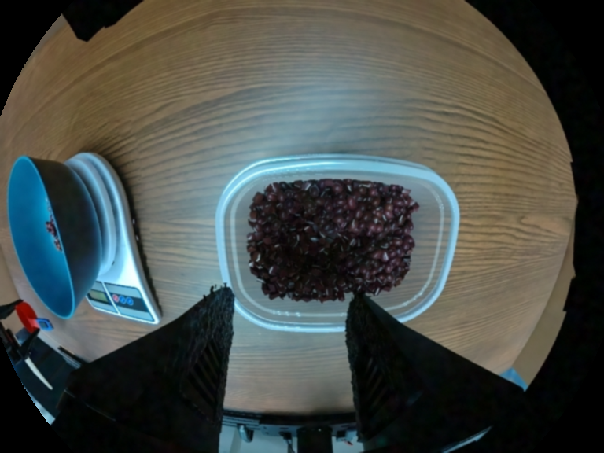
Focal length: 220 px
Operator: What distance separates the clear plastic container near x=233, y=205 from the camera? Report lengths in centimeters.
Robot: 13.1 cm.
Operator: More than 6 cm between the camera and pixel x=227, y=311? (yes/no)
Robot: Yes.
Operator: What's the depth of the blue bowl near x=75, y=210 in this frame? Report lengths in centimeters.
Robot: 11.4 cm.
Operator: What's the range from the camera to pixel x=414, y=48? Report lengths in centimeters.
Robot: 15.1 cm.
